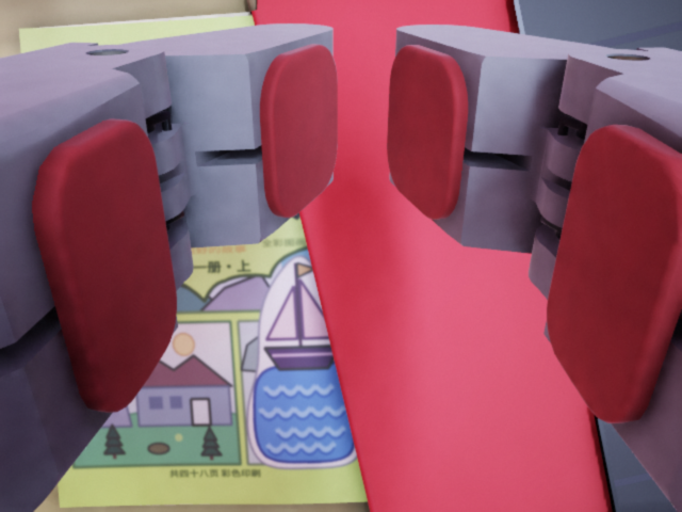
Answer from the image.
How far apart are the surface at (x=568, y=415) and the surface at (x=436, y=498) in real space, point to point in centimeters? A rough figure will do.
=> 7 centimeters
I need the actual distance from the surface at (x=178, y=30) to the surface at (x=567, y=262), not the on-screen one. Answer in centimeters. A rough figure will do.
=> 21 centimeters
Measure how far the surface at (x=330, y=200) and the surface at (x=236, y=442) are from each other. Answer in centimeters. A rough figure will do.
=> 11 centimeters
